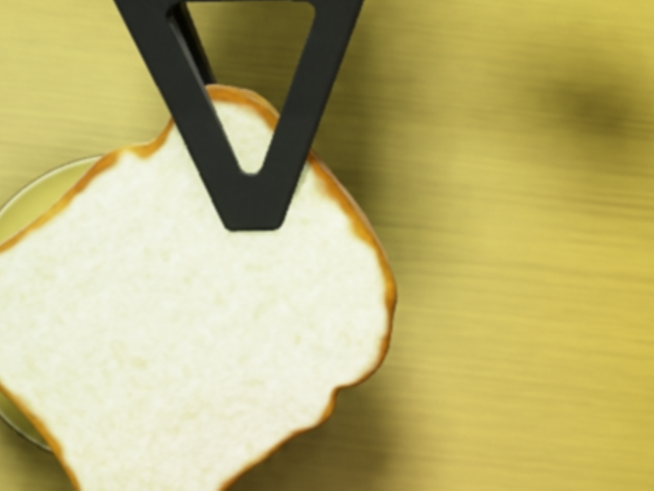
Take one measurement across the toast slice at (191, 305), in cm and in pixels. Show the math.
True size ≈ 10.2 cm
Edges: (34, 425), (345, 188)
Size in the image = √((345 - 34)² + (425 - 188)²) = 391 px
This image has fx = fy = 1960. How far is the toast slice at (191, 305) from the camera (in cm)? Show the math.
Distance = focal length · true size / size in the image = 1960 · 10.2 / 391 = 51.1 cm
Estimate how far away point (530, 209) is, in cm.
61.9
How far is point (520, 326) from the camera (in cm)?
60.7
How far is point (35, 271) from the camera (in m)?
0.501
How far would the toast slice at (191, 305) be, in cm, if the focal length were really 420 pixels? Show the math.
Distance = focal length · true size / size in the image = 420 · 10.2 / 391 = 11.0 cm
